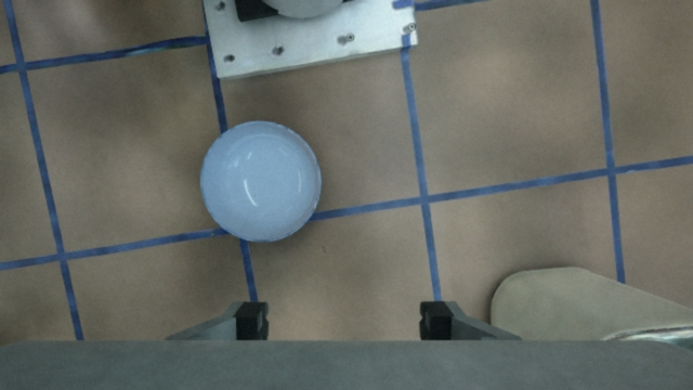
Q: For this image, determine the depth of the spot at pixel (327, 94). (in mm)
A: 406 mm
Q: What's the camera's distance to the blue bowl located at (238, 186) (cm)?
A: 40.4 cm
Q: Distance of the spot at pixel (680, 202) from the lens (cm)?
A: 41.4 cm
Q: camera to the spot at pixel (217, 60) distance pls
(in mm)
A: 389 mm
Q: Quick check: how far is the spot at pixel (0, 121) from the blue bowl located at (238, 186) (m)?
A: 0.318 m
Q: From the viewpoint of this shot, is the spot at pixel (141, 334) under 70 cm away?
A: yep
